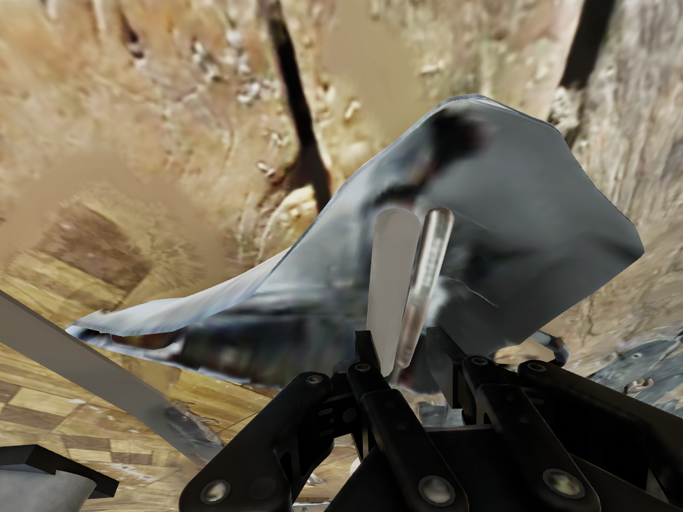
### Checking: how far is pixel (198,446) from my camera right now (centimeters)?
36 centimeters.

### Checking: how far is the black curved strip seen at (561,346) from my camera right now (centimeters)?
24 centimeters.

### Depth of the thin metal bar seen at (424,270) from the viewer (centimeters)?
15 centimeters.

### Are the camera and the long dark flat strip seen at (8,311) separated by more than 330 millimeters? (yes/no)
No.

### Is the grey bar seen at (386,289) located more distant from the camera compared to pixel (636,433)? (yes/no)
Yes.

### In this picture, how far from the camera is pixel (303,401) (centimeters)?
10 centimeters.

